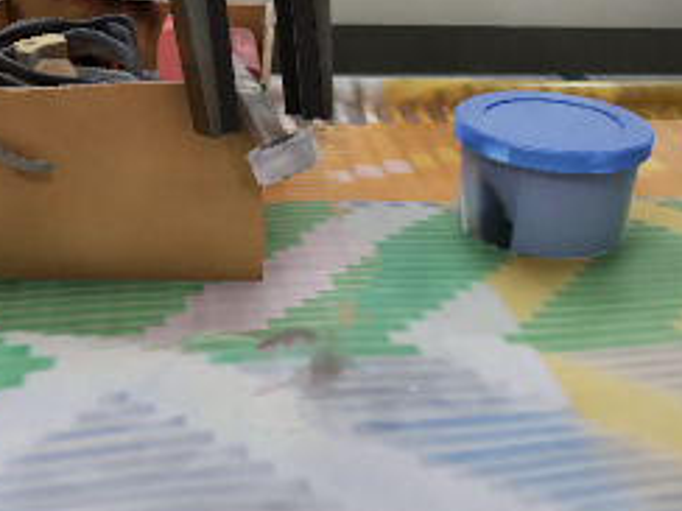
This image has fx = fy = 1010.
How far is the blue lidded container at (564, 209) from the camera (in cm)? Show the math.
Physical size ≈ 8.6 cm
Endpoints: (455, 197), (628, 217)
Size in pixels = √((628 − 455)² + (217 − 197)²) = 174 px
Depth = focal length × physical size ÷ size in pixels = 1010 × 8.6 ÷ 174 = 49.9 cm
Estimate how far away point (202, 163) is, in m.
0.416
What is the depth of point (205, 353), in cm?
38.8
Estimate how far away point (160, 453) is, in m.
0.330
